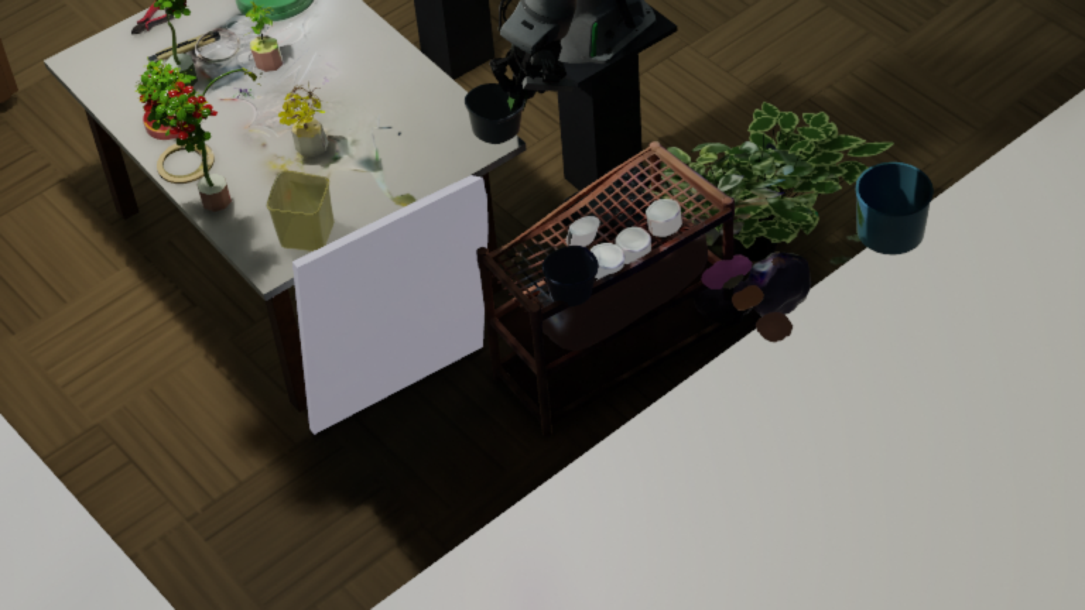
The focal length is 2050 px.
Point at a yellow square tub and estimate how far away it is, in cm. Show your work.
Position in the image: (290, 201)
Edges: (295, 249), (305, 173)
Size in pixels = sqrt((305 - 295)^2 + (249 - 173)^2) = 77 px
Physical size ≈ 13.0 cm
Depth = focal length * physical size / size in pixels = 2050 * 13.0 / 77 = 346.1 cm
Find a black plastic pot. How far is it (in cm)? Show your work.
Position in the image: (490, 105)
Edges: (495, 83), (495, 143)
Size in pixels = 143 - 83 = 60 px
Physical size ≈ 10.1 cm
Depth = focal length * physical size / size in pixels = 2050 * 10.1 / 60 = 345.1 cm
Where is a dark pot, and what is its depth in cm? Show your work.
Position in the image: (574, 260)
Edges: (570, 245), (570, 306)
Size in pixels = 306 - 245 = 61 px
Physical size ≈ 10.5 cm
Depth = focal length * physical size / size in pixels = 2050 * 10.5 / 61 = 352.9 cm
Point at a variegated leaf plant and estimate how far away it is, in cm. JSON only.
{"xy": [733, 174], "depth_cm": 379.2}
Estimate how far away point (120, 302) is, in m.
3.994
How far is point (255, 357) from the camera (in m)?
3.878
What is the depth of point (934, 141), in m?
4.147
